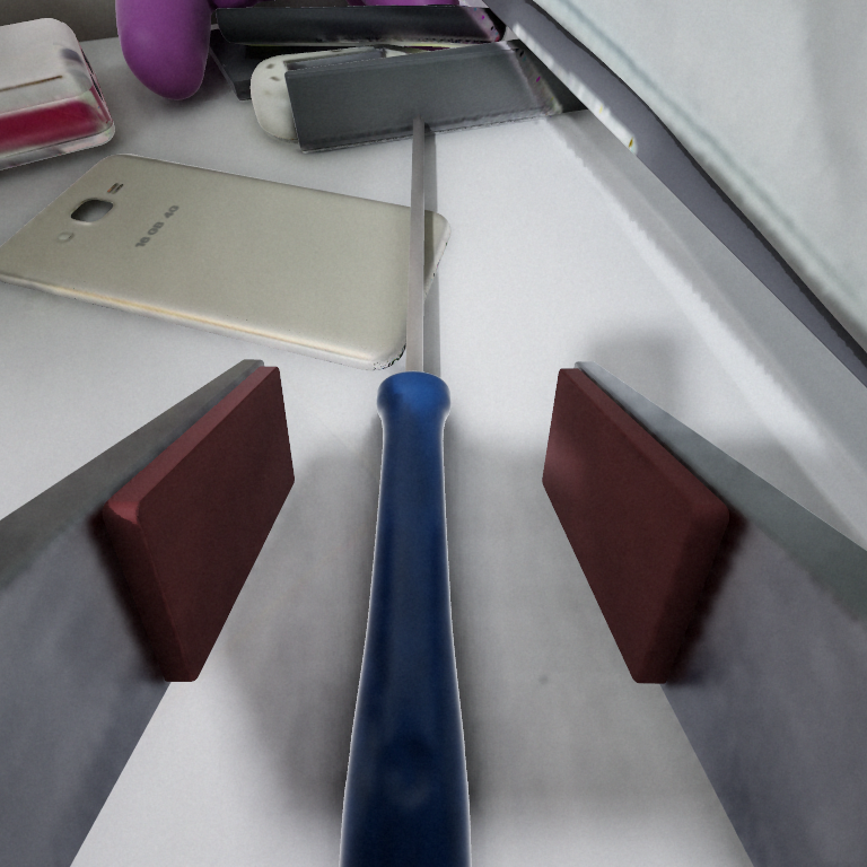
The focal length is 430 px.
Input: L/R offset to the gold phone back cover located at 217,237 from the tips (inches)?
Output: Left by 2.9 in.
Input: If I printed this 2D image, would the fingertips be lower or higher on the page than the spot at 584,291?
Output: Lower.
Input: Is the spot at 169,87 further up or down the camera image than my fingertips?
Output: Up.
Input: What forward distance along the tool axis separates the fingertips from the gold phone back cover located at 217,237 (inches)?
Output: Roughly 3.9 in.
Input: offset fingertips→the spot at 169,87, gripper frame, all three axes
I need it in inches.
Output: Left by 4.5 in, up by 3.5 in, forward by 6.8 in.
